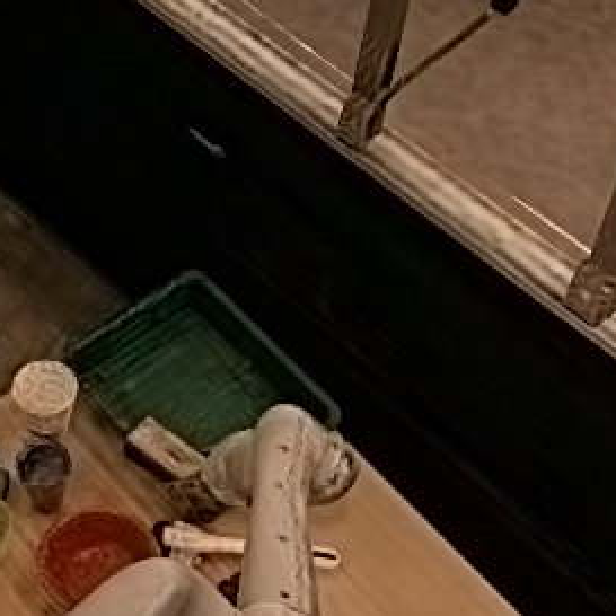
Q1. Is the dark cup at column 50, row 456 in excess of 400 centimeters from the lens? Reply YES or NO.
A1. NO

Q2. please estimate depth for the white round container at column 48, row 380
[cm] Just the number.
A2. 223

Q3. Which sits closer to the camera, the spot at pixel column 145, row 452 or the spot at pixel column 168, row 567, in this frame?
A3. spot at pixel column 168, row 567

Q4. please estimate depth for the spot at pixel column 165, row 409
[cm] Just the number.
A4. 230

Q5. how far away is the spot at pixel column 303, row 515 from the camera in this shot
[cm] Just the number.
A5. 175

